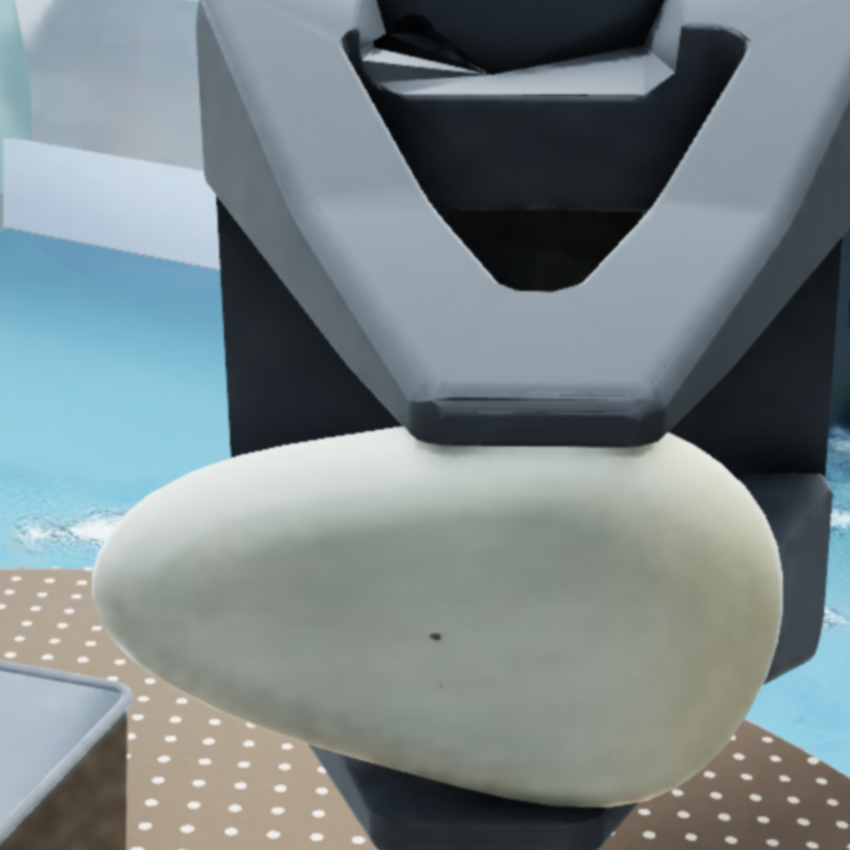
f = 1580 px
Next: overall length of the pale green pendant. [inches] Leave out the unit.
1.7
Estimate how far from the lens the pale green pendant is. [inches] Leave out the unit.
3.7
